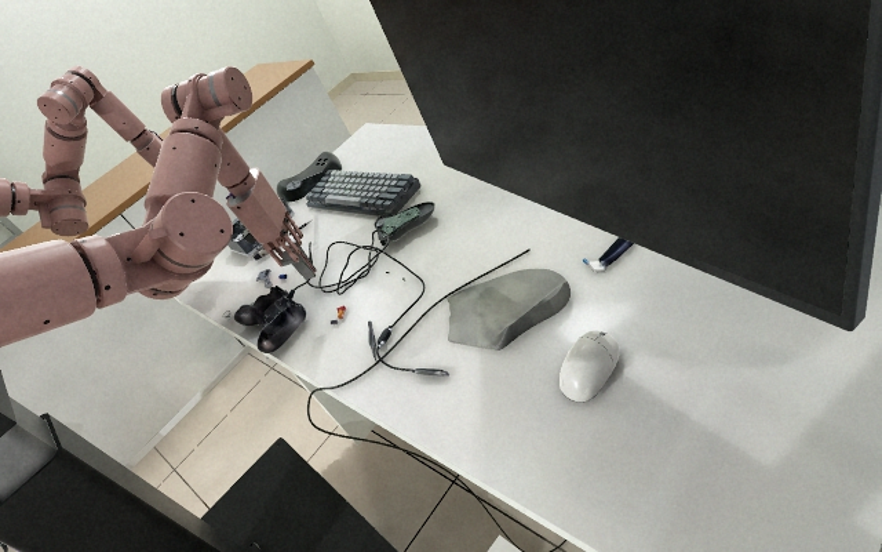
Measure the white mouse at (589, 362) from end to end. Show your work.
Actual size ~ 9.8 cm
Edges: (568, 398), (607, 333)
Apparent size = sqrt((607 - 568)**2 + (398 - 333)**2) = 76 px
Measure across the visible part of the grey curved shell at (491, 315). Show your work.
Actual size ~ 19.4 cm
Edges: (449, 330), (570, 288)
Apparent size = sqrt((570 - 449)**2 + (330 - 288)**2) = 128 px
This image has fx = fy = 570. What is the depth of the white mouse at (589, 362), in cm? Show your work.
Depth = focal length * actual size / apparent size = 570 * 9.8 / 76 = 73.5 cm
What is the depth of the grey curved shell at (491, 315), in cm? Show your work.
Depth = focal length * actual size / apparent size = 570 * 19.4 / 128 = 86.4 cm
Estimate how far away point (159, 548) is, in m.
0.95
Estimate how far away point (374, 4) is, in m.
0.73
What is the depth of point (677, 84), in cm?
42.8
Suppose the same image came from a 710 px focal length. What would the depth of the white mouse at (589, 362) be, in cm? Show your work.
Depth = focal length * actual size / apparent size = 710 * 9.8 / 76 = 91.6 cm
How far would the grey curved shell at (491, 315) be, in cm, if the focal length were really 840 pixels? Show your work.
Depth = focal length * actual size / apparent size = 840 * 19.4 / 128 = 127.3 cm
